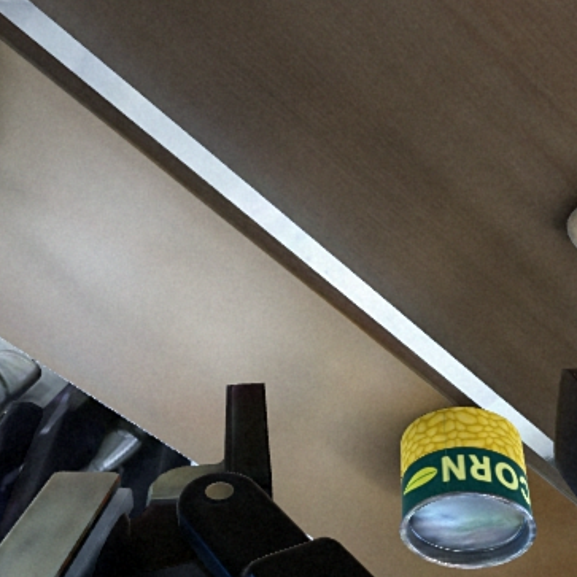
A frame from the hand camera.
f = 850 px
Which of the surface at column 326, row 97 and the surface at column 515, row 525 sits nearer to my fingertips? the surface at column 515, row 525
Report the distance the corn can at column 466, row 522 lies ahead of the fingertips along the gripper's heading. In centimetres, please. approximately 21.4 centimetres
Can you see if the corn can is left of the fingertips? no
